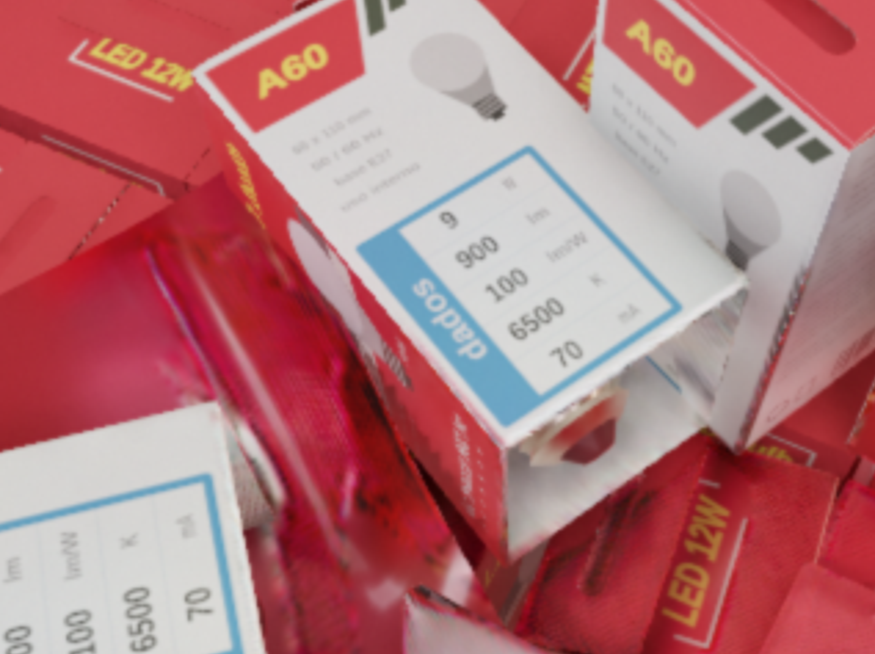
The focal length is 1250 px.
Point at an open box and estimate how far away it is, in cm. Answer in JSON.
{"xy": [393, 169], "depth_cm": 24.1}
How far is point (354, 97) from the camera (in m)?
0.248
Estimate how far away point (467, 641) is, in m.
0.224
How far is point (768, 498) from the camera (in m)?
0.278
